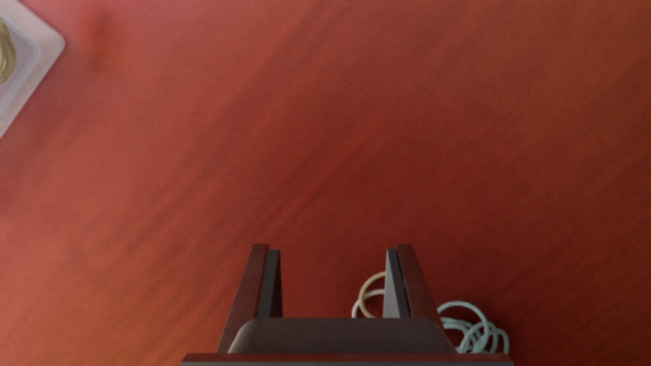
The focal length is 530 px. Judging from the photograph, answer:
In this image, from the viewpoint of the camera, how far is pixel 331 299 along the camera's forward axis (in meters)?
0.190

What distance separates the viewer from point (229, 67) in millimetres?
157

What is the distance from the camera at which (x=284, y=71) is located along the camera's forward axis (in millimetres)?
158

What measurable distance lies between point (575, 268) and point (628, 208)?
0.027m

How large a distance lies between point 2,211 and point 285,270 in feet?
0.319

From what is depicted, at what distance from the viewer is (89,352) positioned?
7.89 inches

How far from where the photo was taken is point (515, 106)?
0.162 meters

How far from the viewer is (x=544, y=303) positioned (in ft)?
0.626

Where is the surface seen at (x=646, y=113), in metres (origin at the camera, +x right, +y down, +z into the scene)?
(0.099, -0.022, 0.162)

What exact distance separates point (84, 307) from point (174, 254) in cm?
4.2

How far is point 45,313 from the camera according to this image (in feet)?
0.634

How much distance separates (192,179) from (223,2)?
5.7 centimetres

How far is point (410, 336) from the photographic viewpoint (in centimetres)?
5.3

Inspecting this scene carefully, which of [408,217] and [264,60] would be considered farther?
[408,217]

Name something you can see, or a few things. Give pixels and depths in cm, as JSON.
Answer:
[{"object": "cream hair tie", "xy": [366, 285], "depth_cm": 18.4}, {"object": "light blue hair tie", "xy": [481, 316], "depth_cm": 18.6}]

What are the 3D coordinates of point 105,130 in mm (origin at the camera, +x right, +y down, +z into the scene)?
(-69, -16, 165)

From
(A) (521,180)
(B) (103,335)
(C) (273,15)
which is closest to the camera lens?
(C) (273,15)

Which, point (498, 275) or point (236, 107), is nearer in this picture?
point (236, 107)
